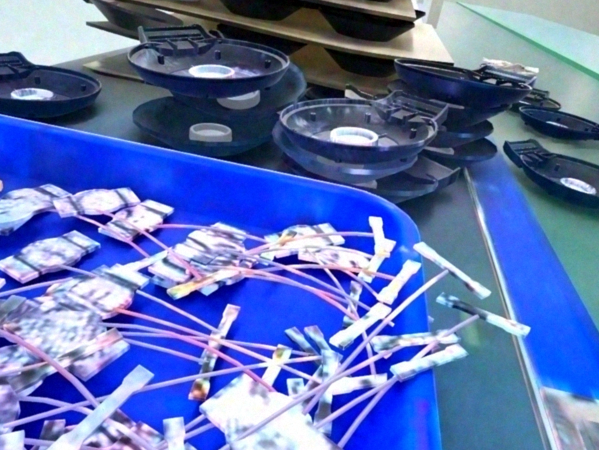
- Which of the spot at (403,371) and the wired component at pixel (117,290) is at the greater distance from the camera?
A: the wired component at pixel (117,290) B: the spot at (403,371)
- A
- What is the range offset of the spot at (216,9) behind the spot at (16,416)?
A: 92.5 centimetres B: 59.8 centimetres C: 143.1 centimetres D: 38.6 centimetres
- D
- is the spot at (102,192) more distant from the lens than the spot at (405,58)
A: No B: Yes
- A
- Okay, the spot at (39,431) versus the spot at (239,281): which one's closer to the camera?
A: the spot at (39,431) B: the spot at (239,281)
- A
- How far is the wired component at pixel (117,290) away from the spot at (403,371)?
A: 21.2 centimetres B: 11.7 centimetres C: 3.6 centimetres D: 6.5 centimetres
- B
